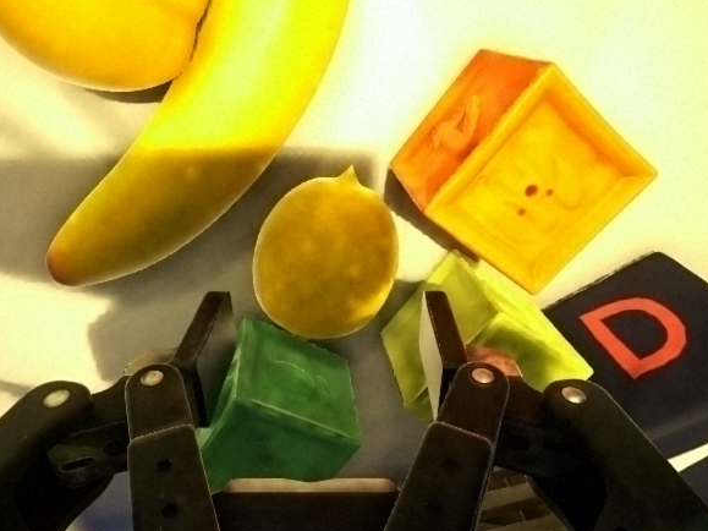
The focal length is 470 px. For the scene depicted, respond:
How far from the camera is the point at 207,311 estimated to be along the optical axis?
13.4 centimetres

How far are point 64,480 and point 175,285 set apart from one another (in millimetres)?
105

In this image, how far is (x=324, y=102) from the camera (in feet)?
0.573

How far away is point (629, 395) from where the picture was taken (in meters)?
0.174

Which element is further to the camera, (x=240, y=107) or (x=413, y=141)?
(x=413, y=141)

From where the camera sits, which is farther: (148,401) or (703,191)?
(703,191)

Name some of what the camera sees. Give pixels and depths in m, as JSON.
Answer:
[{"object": "orange cube", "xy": [537, 192], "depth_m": 0.147}, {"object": "yellow lemon", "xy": [346, 226], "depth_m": 0.149}, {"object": "yellow banana", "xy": [279, 56], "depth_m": 0.132}]

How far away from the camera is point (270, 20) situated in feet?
0.416

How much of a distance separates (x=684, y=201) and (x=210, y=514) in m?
0.232

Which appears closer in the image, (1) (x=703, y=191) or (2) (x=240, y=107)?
(2) (x=240, y=107)

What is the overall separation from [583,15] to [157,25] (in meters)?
0.146

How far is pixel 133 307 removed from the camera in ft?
0.664

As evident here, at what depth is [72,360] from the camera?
210 mm

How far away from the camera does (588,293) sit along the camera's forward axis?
0.223 meters

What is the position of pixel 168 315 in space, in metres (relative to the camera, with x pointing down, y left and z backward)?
(0.022, 0.081, -0.206)

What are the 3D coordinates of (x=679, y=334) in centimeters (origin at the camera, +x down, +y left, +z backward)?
(2.7, -12.5, -18.3)

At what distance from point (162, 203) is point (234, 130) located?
3.3cm

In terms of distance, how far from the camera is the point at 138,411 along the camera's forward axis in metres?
0.096
